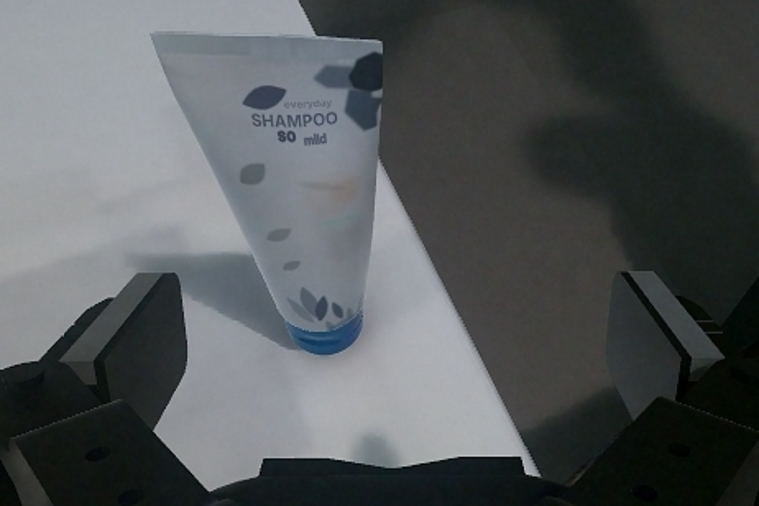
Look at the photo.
The fingertips would draw level with pixel (372, 150) after a forward move of 79 millimeters.
In the pointing direction, the distance still to close between the jaws and pixel (48, 22) is 308 millimeters.
To be aimed dead at pixel (122, 7), I should move in my camera view up.
Seen from the wrist camera, pixel (372, 150) is offset from the fingertips by 8 millimeters to the left.
The gripper is lined up with pixel (48, 22) once it moves 205 millimeters to the left and 37 millimeters up.
Laterally, pixel (122, 7) lies away from the gripper tips by 165 millimeters to the left.
Projected onto the approach axis, the distance from the fingertips to pixel (122, 7) comes to 320 millimeters.
